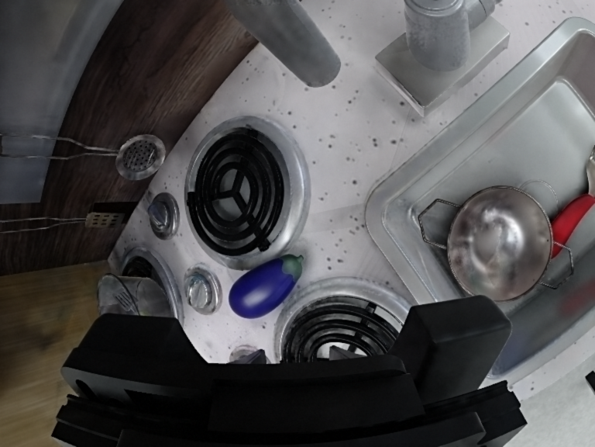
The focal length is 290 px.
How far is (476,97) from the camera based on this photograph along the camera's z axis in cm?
15.5

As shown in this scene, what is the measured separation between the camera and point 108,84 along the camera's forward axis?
172mm

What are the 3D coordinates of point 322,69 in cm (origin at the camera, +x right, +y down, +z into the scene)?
(0.8, -5.0, 8.4)

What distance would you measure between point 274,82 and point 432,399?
24.1cm

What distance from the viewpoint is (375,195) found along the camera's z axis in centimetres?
19.1

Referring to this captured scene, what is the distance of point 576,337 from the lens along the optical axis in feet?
0.402

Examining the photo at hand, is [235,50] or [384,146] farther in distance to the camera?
[235,50]

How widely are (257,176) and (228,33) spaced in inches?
5.06

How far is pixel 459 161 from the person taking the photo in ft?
0.683

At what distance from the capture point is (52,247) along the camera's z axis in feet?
0.882

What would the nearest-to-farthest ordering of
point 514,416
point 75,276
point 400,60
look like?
point 514,416 → point 400,60 → point 75,276

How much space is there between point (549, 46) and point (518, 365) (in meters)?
0.229

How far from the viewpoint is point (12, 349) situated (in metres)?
0.193

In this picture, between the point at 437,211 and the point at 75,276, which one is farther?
the point at 75,276

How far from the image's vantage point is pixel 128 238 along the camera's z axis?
34.2 cm

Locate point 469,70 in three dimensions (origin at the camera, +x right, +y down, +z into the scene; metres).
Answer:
(0.109, -0.097, 0.142)

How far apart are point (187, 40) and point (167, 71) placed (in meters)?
0.032
